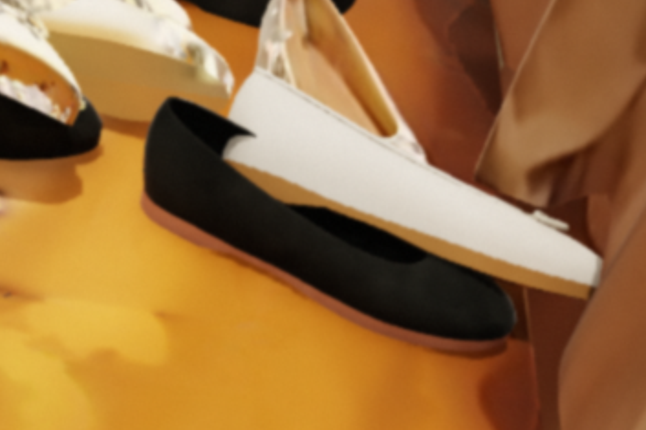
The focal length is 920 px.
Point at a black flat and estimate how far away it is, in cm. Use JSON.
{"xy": [410, 306], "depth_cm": 47.6}
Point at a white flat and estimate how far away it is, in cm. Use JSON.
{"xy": [343, 176], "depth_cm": 50.2}
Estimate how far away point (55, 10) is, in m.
0.537
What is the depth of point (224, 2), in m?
0.738
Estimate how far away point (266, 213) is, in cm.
48.3
